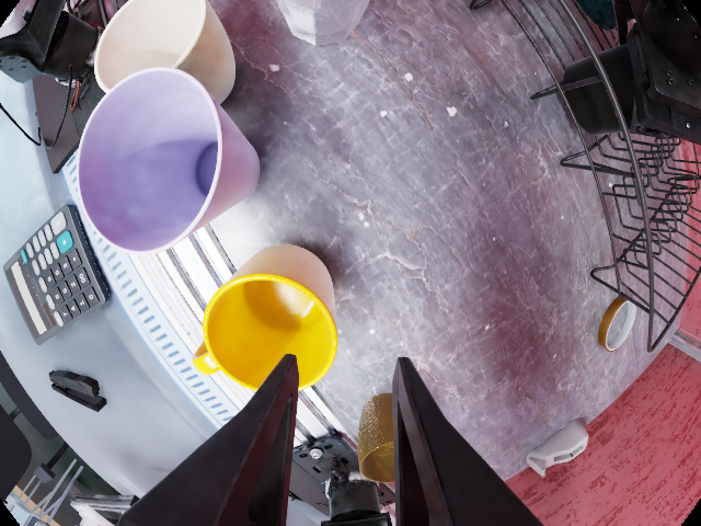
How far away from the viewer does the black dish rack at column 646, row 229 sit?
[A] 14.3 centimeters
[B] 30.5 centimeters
[A]
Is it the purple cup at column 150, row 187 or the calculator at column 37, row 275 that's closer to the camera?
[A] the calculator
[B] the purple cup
[B]
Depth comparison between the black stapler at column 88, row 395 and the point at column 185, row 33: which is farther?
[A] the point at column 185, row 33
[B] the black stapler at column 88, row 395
[B]
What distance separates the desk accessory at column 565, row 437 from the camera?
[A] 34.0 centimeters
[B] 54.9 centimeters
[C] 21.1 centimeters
[A]
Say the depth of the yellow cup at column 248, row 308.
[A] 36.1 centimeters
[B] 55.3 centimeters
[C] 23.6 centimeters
[C]
